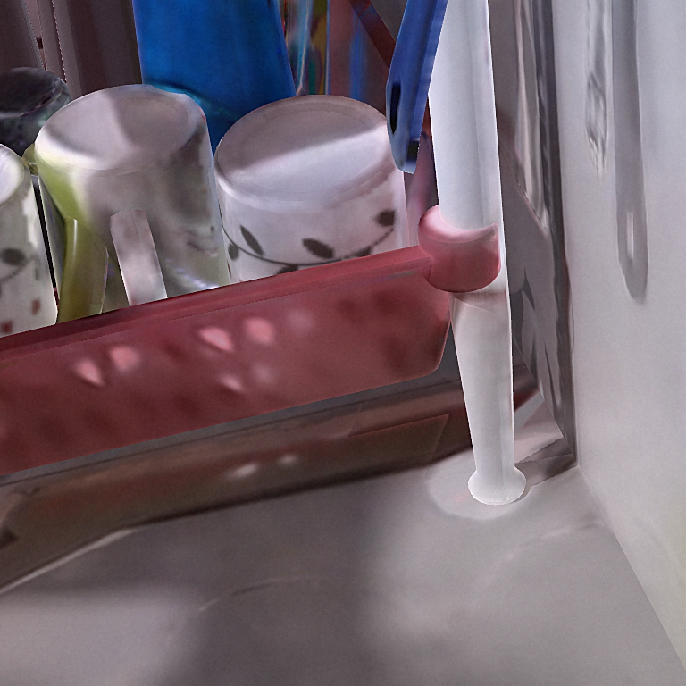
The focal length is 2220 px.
Input: I need to know: is the red plastic rack seen at (233, 358) nearer the camera than the blue kitchen utensil seen at (406, 95) is? (Y/N)
Output: N.
Input: How much distance separates the camera from point (36, 255)? No need to be exact.
Output: About 88 centimetres.
Input: Point (76, 228) — depth? No need to be exact.
Output: About 87 centimetres.
